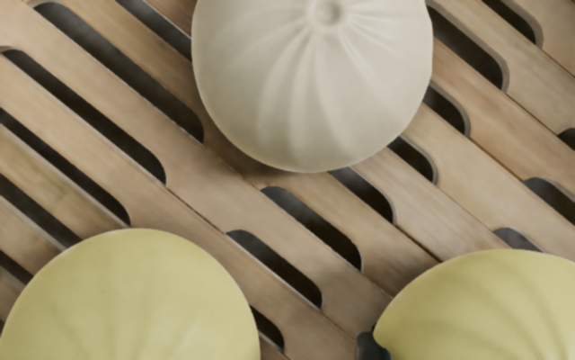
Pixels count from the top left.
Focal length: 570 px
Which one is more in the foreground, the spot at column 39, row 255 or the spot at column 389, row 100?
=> spot at column 389, row 100
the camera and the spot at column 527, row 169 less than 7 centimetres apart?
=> No.
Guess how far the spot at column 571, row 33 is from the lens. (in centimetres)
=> 13.9
